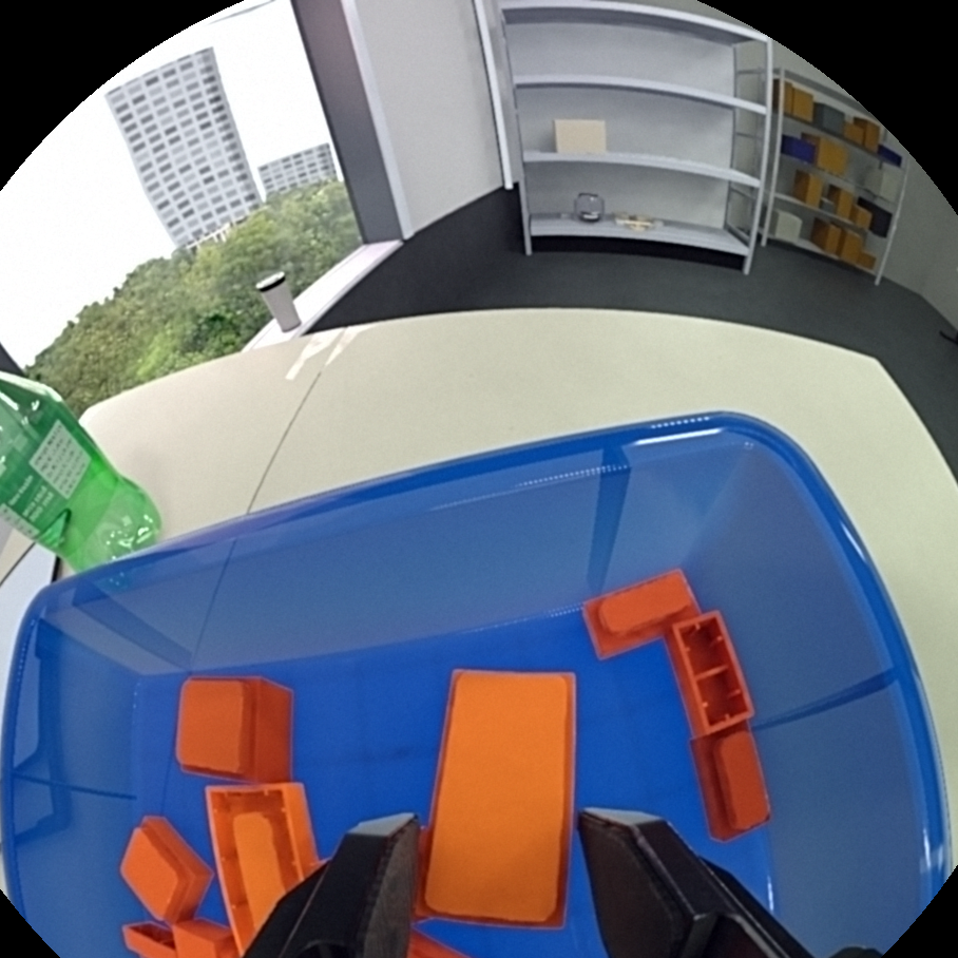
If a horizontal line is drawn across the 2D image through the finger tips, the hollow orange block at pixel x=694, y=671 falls above it.
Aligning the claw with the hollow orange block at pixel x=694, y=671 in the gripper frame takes 5.6cm right and 3.0cm up.
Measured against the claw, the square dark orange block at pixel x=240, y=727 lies left.
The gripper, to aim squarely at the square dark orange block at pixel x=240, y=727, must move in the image up.
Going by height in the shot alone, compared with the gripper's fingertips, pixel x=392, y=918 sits lower.
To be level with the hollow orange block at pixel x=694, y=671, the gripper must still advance 1.6cm.
